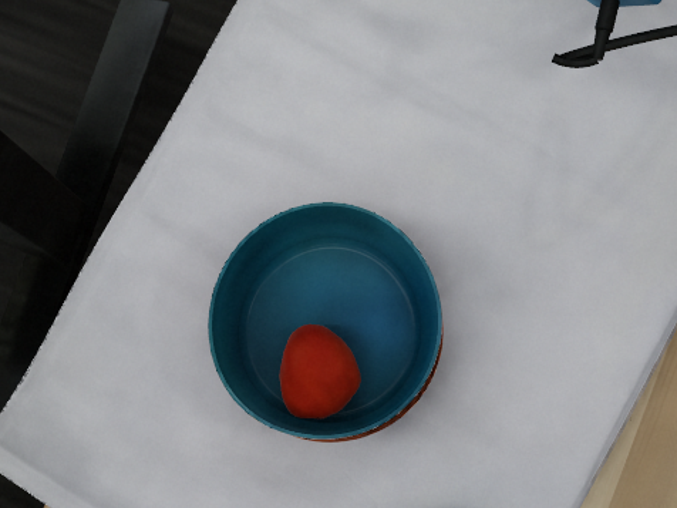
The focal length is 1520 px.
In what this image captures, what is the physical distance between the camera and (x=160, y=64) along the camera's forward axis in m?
1.94

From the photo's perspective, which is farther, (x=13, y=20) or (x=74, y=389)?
(x=13, y=20)

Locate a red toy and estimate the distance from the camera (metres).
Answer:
(316,359), 0.770 metres

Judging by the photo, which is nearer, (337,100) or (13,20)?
(337,100)

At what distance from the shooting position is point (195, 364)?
2.768ft

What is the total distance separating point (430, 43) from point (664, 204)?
0.526ft

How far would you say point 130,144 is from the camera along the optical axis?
192.4 centimetres

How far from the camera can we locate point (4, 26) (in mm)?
1962

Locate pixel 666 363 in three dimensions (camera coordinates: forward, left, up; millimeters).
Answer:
(828, -180, -60)

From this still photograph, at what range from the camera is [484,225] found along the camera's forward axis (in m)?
0.84

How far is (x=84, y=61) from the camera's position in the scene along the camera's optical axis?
1946 mm

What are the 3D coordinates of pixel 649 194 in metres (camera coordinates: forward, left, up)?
(0.842, -0.173, 0.033)

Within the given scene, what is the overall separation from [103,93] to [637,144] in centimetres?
107.1

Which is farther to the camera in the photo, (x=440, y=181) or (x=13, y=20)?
(x=13, y=20)

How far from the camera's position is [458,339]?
83.6cm

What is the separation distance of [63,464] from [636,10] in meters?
0.41

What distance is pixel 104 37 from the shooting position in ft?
6.39

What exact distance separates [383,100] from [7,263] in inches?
44.99
